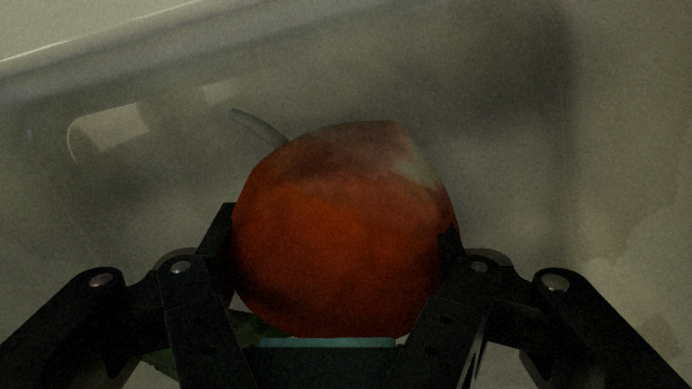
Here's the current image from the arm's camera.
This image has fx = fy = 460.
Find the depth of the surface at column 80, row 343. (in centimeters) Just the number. 10.0
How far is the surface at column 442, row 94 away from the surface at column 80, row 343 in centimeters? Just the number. 14.1
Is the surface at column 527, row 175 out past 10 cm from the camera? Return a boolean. true
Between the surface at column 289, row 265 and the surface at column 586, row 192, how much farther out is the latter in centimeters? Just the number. 3.8
